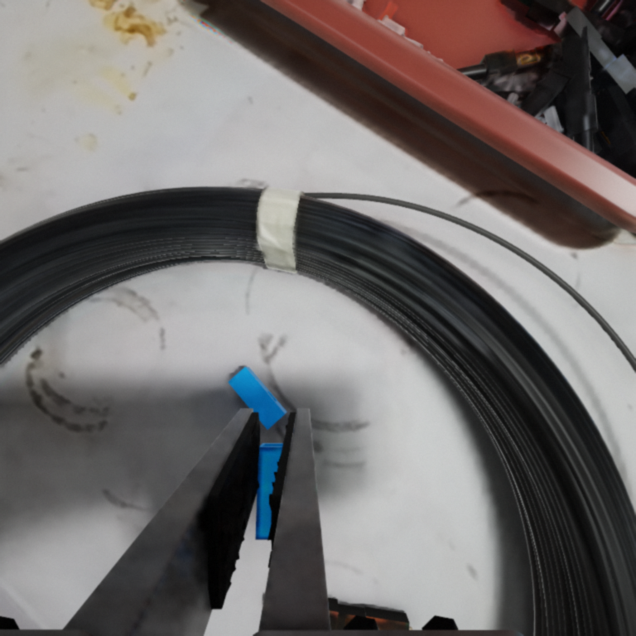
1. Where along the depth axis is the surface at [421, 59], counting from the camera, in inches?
5.1
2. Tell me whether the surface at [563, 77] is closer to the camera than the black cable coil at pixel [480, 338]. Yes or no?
No
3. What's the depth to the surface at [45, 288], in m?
0.129
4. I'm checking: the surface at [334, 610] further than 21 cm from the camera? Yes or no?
No
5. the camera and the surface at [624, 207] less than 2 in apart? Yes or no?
No
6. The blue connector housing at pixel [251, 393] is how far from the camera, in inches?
5.5
